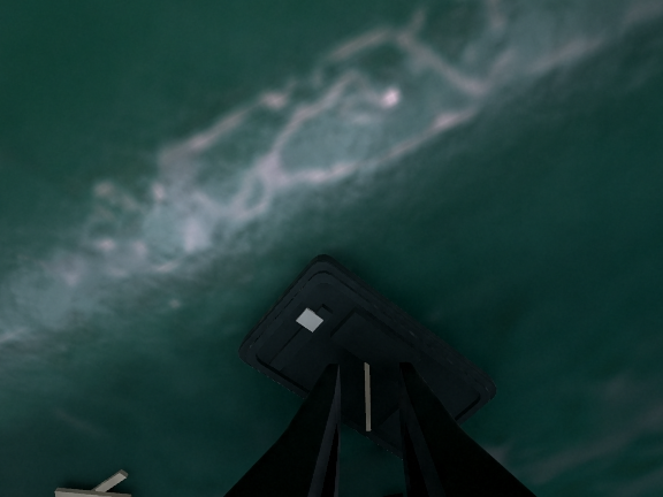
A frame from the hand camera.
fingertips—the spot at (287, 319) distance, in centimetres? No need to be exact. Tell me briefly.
The spot at (287, 319) sits 3cm from the gripper's fingertips.
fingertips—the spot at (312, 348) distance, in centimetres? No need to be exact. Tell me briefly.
The spot at (312, 348) sits 2cm from the gripper's fingertips.
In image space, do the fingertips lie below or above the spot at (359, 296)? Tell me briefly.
In the camera image, the fingertips are below the spot at (359, 296).
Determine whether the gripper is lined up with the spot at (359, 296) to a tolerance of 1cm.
No.
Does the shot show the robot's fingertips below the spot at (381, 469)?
No.
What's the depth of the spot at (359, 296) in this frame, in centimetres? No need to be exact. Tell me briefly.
The spot at (359, 296) has a depth from the camera of 10cm.
